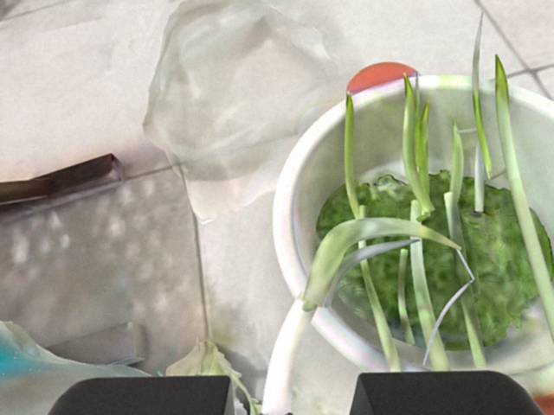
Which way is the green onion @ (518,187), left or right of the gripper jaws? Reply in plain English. Going by the photo, right.
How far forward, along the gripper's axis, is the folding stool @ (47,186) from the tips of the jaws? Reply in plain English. The folding stool @ (47,186): 32.3 centimetres.
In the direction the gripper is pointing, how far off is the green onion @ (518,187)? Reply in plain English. 15.3 centimetres ahead.
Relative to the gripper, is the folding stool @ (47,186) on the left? yep
